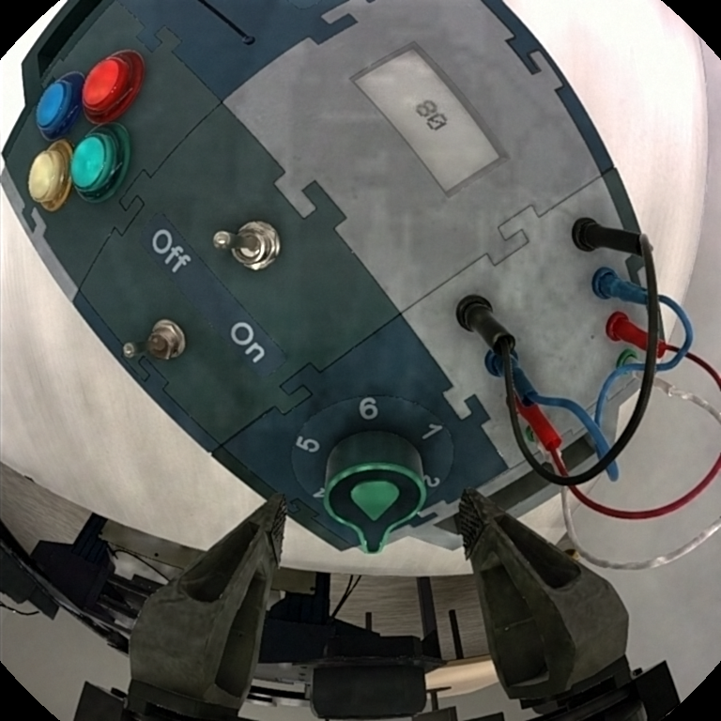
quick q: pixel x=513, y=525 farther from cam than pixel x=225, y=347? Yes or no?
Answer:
No.
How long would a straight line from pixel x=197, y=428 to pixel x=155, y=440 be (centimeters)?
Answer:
16.8
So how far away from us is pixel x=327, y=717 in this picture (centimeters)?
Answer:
17.9
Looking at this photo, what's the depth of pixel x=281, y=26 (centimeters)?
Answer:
6.6
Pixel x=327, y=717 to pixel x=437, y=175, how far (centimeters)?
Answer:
43.2
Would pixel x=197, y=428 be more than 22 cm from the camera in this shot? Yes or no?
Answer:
No.
